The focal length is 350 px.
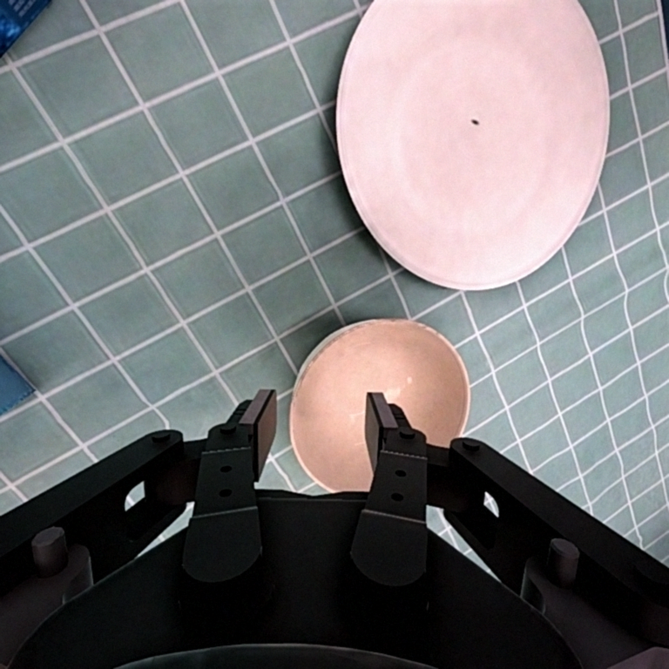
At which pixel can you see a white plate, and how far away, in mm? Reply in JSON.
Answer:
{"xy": [443, 91], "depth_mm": 234}

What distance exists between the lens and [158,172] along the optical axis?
0.209m

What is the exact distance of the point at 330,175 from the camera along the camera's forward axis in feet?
0.765

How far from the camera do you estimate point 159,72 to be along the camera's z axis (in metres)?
0.199

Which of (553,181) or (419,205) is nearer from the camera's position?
(419,205)

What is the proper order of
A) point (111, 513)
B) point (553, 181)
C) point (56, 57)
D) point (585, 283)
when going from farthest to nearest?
point (585, 283), point (553, 181), point (56, 57), point (111, 513)

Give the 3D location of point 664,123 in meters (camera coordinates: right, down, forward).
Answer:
(0.270, -0.173, 0.290)

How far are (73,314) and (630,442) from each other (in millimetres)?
494

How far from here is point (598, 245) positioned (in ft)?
0.980

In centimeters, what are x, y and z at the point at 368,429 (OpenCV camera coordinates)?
(1.4, 4.0, 14.8)

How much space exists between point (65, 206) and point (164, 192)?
0.175ft

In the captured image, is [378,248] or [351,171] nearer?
[351,171]

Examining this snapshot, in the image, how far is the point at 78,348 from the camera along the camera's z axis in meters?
0.216

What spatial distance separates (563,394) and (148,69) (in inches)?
15.51

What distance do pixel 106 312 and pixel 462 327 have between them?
251 mm

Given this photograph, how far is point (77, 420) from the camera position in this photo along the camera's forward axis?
0.225m

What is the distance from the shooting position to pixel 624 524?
1.272 feet

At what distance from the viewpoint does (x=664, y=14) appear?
27.3 centimetres
